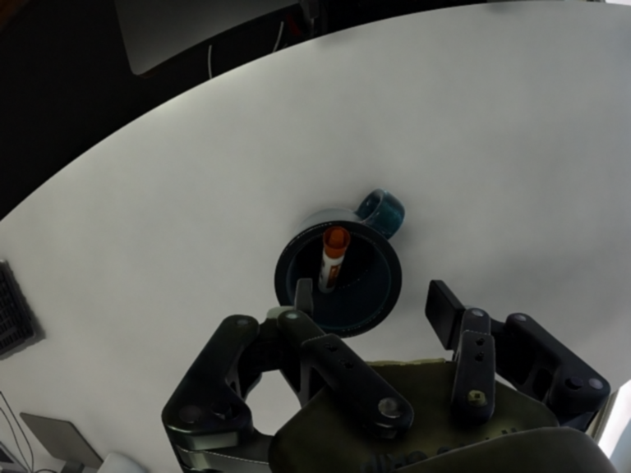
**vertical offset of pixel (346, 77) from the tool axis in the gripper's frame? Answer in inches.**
You'd move 5.9 in up.

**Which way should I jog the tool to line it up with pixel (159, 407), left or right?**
Left for pixel (159, 407).

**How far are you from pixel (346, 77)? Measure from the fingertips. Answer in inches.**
8.9 in in a straight line.

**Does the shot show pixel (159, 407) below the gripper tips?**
Yes.

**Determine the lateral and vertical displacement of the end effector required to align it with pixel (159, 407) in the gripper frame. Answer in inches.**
You'd move 10.9 in left and 11.8 in down.

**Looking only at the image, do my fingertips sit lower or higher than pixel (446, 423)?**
In the image, the fingertips appear higher than pixel (446, 423).

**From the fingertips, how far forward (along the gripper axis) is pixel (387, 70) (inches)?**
That'd be 6.6 in.

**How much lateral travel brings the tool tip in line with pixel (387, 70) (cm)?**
Best guess: 4.5 cm right.

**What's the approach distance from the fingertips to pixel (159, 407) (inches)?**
Estimated 6.6 in.

